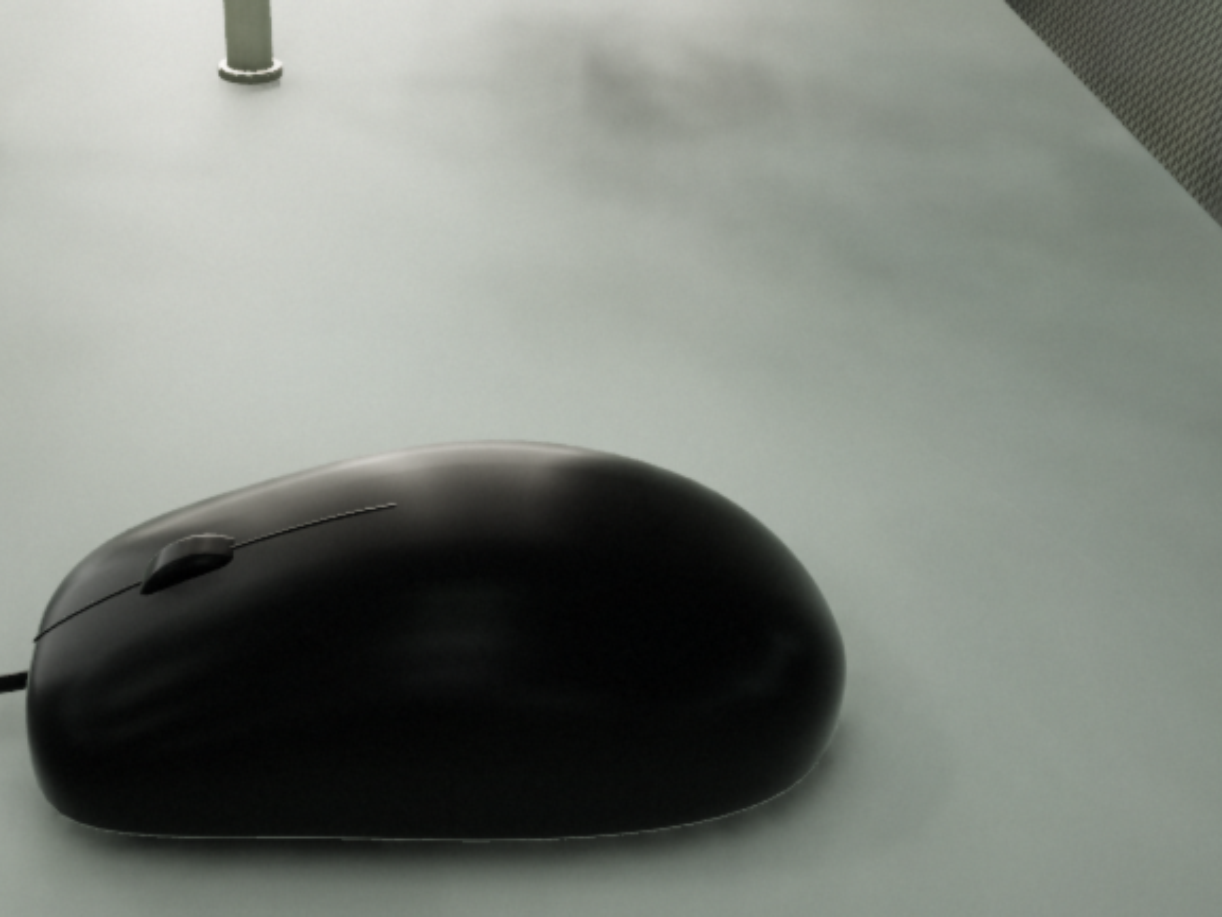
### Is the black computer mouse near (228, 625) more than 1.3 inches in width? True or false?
True.

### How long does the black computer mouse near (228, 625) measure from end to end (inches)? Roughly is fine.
4 inches.

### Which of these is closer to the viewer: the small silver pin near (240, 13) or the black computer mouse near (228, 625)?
The black computer mouse.

